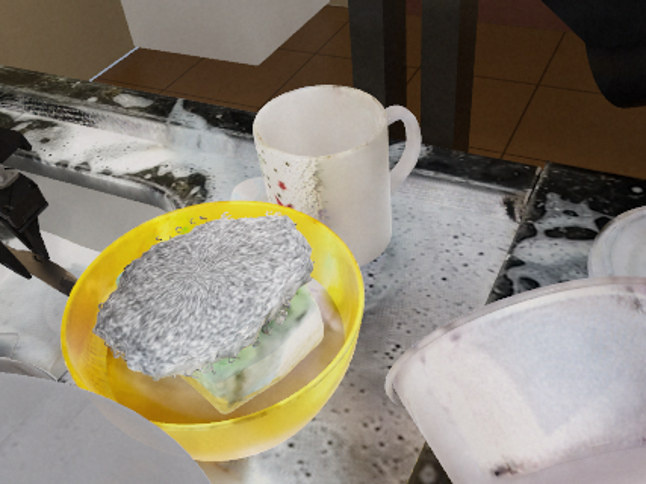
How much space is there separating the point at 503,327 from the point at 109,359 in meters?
0.20

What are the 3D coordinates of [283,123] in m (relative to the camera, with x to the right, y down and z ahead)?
(-0.025, -0.076, 0.423)

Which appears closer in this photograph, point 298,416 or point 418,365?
point 418,365

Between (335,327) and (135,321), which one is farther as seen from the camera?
(335,327)

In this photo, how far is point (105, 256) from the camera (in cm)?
33.5

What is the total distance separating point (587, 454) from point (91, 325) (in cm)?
23.0

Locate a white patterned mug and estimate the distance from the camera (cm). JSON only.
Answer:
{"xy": [330, 171], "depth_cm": 36.5}

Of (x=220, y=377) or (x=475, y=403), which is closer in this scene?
(x=475, y=403)

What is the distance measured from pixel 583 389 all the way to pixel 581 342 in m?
0.01

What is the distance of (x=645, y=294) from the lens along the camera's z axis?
0.761ft

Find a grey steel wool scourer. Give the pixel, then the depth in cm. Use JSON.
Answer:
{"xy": [194, 289], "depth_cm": 28.6}

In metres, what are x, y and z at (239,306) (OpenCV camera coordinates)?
(-0.035, 0.027, 0.279)

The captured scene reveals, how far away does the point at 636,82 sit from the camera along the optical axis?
0.41 meters

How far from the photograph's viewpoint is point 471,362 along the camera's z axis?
228 mm

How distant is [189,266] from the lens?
0.971 ft

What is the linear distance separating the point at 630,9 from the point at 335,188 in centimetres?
18.2

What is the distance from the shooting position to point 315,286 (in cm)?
35.3

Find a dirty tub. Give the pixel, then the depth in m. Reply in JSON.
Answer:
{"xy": [610, 378], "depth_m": 0.216}

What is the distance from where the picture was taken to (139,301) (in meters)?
0.29

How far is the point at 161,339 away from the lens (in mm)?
275
